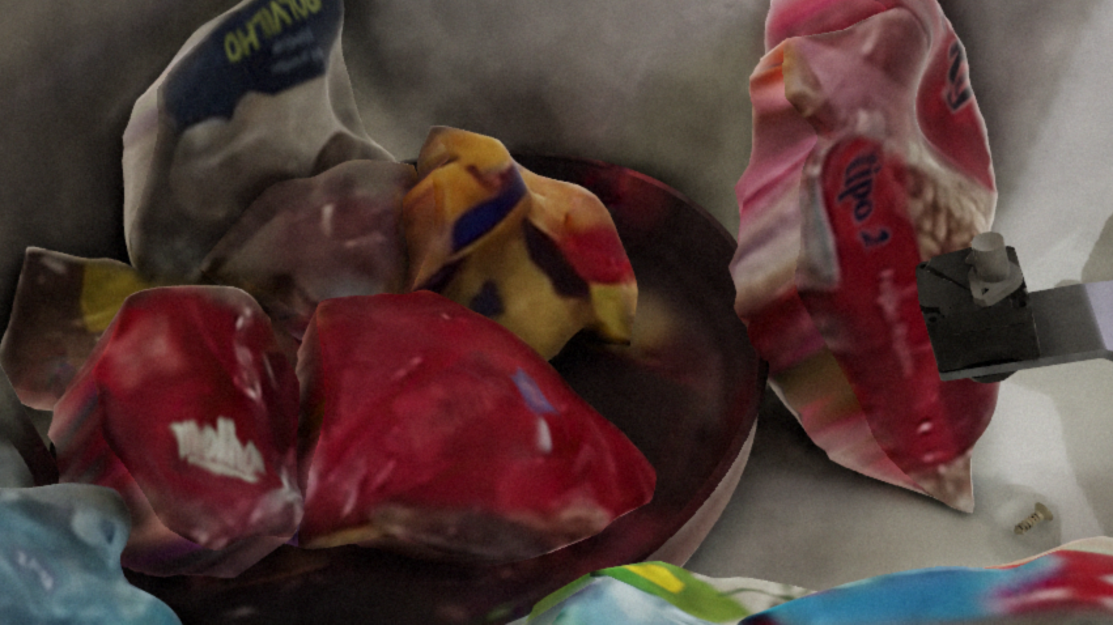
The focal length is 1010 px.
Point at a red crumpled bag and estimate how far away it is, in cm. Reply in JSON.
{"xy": [390, 441], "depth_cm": 36.3}
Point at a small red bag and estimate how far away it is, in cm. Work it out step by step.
Location: (217, 407)
Opposite edges: (168, 286), (179, 573)
Size in the image = √((179 - 168)² + (573 - 286)²) = 287 px
True size ≈ 10.2 cm
Distance from the camera = focal length × true size / size in the image = 1010 × 10.2 / 287 = 35.9 cm
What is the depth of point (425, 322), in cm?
40.6
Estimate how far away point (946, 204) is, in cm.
37.8
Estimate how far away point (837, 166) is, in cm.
35.3
